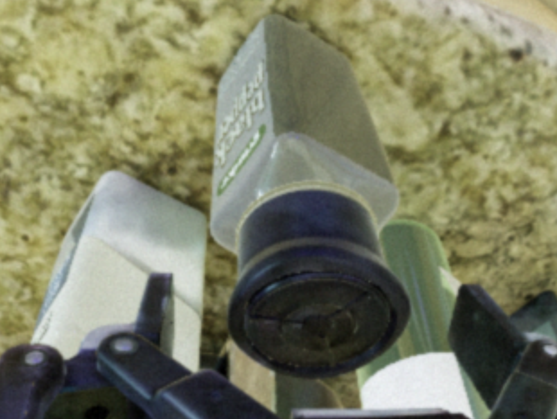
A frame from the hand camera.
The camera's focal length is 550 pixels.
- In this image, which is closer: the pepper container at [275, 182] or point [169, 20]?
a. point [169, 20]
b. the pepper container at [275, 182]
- b.
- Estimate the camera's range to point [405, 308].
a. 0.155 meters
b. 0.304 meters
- a.
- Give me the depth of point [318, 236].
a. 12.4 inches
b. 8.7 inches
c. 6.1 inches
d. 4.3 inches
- c.
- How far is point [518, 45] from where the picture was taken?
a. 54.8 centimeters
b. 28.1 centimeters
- b.
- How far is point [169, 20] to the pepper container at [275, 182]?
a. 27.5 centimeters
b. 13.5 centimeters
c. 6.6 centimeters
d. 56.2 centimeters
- b.
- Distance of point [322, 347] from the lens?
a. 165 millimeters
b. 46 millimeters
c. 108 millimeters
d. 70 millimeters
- a.
